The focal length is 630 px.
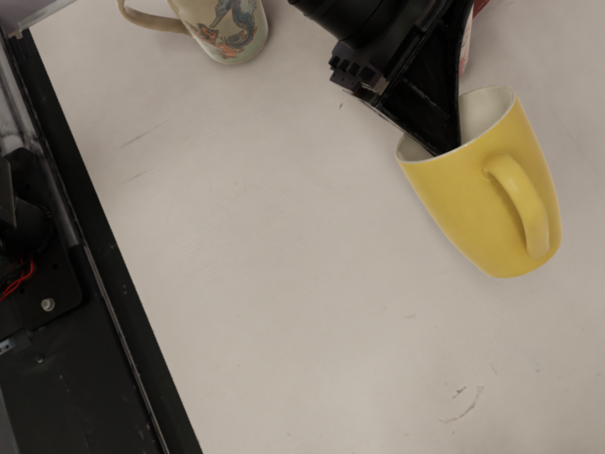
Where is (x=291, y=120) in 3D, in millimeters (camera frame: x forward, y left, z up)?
(660, 11, 112)

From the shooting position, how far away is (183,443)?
2.011 ft

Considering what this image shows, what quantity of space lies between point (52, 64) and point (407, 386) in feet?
1.770

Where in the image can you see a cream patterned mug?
(200, 21)

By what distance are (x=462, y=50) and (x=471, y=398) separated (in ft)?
1.033

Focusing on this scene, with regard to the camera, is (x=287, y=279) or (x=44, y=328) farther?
(x=44, y=328)

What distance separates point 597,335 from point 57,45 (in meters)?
0.658

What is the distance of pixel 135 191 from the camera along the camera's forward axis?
67.3 centimetres

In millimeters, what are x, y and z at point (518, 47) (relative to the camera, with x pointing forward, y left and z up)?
(633, -220, 183)

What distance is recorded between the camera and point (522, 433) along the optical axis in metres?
0.534

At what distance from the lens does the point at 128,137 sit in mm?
693

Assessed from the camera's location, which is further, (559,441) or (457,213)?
(559,441)

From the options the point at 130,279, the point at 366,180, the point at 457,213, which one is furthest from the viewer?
the point at 130,279

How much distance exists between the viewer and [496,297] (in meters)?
0.569

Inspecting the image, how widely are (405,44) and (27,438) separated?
517 millimetres

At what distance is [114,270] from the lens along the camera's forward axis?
67.9cm

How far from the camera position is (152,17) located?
64.7cm

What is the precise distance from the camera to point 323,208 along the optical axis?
0.626m
